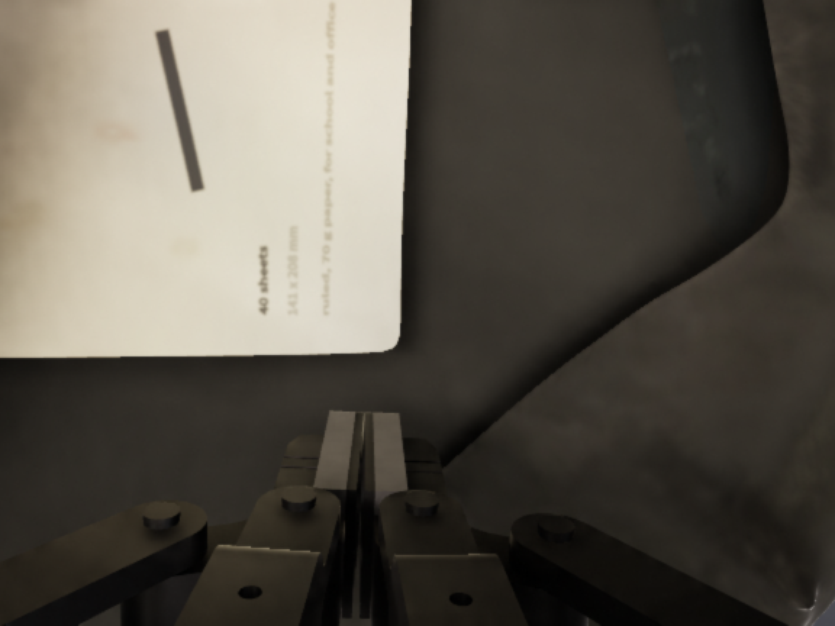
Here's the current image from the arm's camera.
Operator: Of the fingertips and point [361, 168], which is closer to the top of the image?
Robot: Point [361, 168] is nearer the top of the image than the fingertips.
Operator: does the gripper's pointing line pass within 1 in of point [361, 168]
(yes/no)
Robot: no
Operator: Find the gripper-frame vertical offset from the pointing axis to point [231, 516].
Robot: Move the gripper 0.9 in down.
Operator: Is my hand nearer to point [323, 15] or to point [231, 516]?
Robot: Looks like point [231, 516].
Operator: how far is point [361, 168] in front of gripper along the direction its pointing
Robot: That'd be 1.0 in.
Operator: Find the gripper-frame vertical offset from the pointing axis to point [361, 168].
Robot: The gripper should go 2.2 in up.
